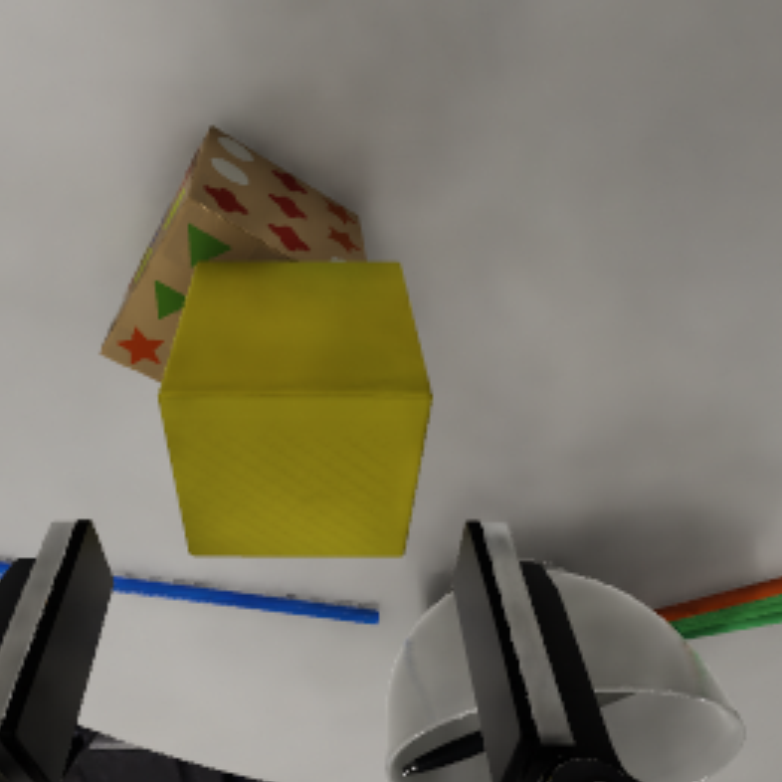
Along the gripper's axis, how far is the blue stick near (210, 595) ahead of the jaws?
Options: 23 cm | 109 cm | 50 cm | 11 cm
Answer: 11 cm
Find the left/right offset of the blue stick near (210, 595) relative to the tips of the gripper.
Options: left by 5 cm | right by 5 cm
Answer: left by 5 cm
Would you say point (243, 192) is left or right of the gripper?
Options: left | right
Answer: left
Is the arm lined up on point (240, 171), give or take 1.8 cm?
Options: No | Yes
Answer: No
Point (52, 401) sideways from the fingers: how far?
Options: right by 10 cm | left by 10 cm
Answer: left by 10 cm
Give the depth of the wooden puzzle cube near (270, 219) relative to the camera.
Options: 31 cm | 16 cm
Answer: 16 cm
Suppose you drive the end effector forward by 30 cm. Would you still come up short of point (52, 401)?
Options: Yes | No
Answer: No
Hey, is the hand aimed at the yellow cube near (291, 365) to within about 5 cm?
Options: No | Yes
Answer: Yes
